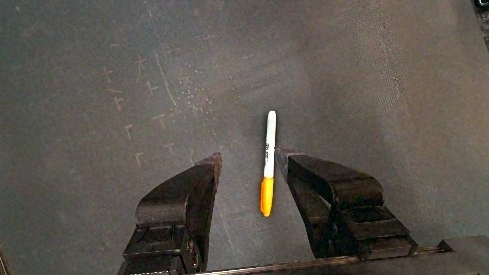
- the white pen @ x=267, y=167 lateral offset from jaws: Right by 0.031 metres.
- axial distance tip to the orange cylinder @ x=267, y=184: 0.045 metres.
- wrist frame vert delta from the gripper axis to the point at x=471, y=154: Down by 0.046 metres.
- in-plane offset from the gripper axis to the orange cylinder @ x=267, y=184: Right by 0.029 metres, then down by 0.084 metres.
